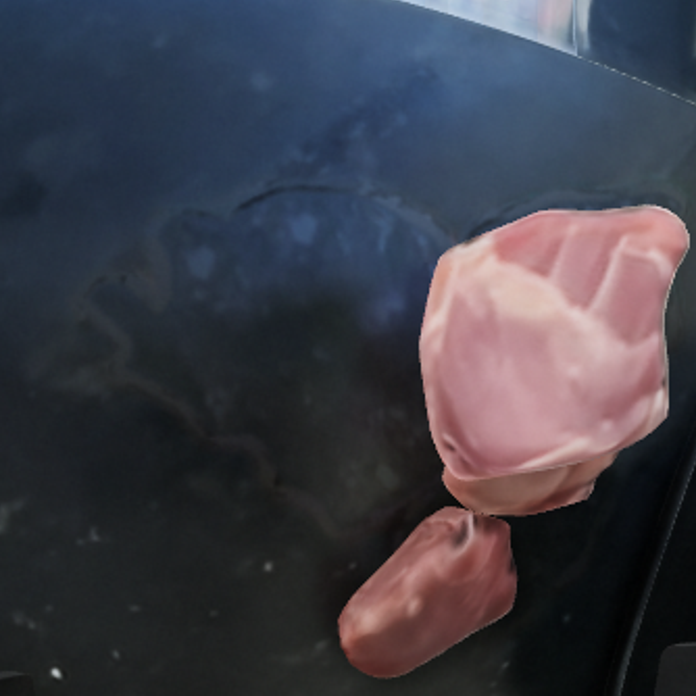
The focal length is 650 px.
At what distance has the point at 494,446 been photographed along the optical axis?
0.134m

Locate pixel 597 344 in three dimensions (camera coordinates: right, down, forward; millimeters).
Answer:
(58, 0, 143)

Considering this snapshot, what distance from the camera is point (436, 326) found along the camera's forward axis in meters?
0.158

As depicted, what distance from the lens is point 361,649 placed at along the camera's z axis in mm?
164

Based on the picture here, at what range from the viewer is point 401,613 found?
6.25 inches

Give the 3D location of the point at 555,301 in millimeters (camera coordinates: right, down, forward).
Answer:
(50, -11, 153)

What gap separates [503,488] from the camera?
0.547 ft

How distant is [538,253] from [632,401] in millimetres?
49

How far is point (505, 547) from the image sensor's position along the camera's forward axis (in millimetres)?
177

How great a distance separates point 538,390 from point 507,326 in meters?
0.019

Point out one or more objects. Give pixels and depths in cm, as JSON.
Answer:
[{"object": "thick meat chunk", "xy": [572, 369], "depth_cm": 13.8}]

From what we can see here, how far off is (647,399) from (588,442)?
0.081ft

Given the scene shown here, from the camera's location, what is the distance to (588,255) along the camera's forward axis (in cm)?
16.9

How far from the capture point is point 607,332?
0.482ft

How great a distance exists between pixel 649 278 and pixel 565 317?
1.36 inches
